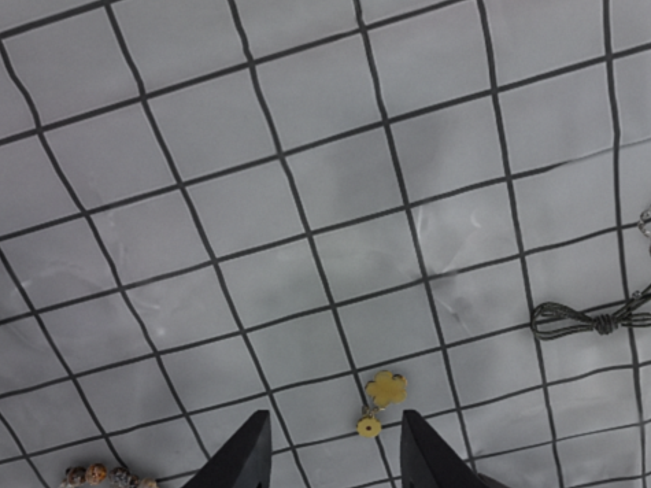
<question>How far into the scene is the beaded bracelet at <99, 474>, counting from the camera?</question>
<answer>About 266 mm</answer>
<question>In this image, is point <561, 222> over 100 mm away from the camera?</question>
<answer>Yes</answer>
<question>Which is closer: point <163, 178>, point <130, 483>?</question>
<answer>Point <163, 178></answer>
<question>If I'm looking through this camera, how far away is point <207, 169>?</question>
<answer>About 216 mm</answer>
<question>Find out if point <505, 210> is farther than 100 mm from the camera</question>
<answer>Yes</answer>
